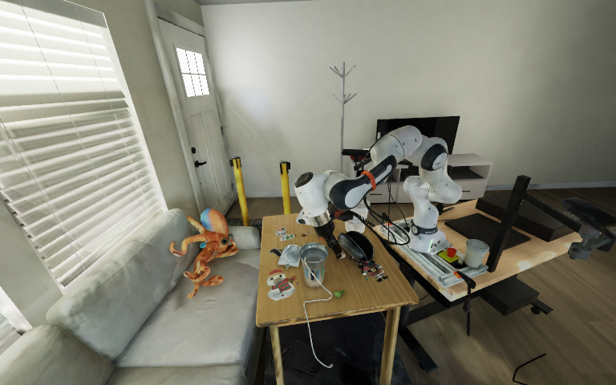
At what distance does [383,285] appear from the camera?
2.583ft

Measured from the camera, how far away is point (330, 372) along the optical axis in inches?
41.01

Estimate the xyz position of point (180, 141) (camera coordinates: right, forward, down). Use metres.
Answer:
(-1.138, 2.127, -0.456)

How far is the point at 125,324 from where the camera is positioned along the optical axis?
114.7 centimetres

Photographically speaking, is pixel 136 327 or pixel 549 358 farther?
pixel 549 358

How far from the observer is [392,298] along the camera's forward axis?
0.737 metres

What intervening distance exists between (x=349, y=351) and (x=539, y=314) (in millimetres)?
1569

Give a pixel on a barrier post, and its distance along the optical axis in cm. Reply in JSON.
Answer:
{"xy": [244, 204], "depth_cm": 226.4}

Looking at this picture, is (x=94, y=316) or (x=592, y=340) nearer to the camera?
(x=94, y=316)

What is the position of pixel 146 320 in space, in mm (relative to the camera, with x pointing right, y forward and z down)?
(-883, 1299, 699)

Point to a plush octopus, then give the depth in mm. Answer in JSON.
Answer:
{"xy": [214, 236], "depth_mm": 1649}

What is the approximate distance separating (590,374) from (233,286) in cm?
211.2

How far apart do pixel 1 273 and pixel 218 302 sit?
0.855m

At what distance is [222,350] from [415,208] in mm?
1165

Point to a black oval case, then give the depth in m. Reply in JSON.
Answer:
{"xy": [362, 243], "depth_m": 0.949}

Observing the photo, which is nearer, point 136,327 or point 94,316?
point 94,316

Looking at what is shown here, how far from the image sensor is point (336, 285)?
0.795 metres

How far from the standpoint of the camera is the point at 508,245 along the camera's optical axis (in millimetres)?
1306

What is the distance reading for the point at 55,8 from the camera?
111.1cm

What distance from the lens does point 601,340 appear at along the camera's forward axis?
151.3 cm
